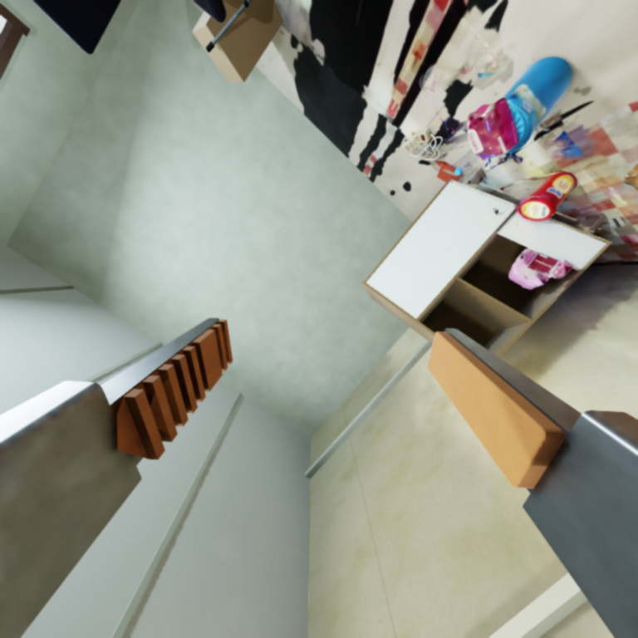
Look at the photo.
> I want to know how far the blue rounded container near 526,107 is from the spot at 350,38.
Roughly 100.2 centimetres in a straight line.
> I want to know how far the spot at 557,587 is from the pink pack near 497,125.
Roughly 149.3 centimetres in a straight line.
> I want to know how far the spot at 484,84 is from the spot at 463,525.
Roughly 191.0 centimetres in a straight line.
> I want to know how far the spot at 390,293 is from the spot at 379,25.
Roughly 124.5 centimetres in a straight line.
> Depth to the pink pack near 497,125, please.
Maybe 75.5 centimetres.
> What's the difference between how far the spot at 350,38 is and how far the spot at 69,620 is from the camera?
31.9 centimetres.
